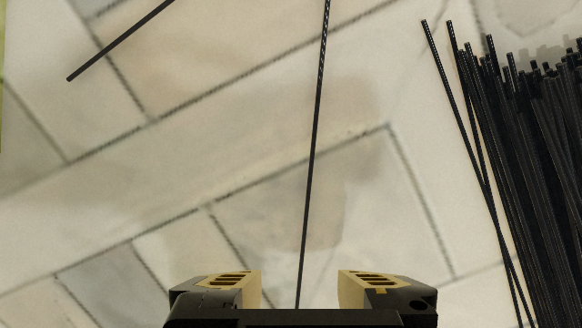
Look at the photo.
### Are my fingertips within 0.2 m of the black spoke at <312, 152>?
yep

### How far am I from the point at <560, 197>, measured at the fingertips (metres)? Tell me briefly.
approx 0.143 m

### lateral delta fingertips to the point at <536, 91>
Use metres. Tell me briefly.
About 0.111 m right.

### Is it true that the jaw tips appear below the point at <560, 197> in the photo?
Yep.

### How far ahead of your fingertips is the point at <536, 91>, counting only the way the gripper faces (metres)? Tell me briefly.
Roughly 0.009 m.

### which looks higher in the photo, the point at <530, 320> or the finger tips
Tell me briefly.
The finger tips are higher in the photo.

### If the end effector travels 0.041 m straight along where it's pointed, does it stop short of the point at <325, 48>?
nope

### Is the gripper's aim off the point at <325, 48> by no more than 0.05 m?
nope

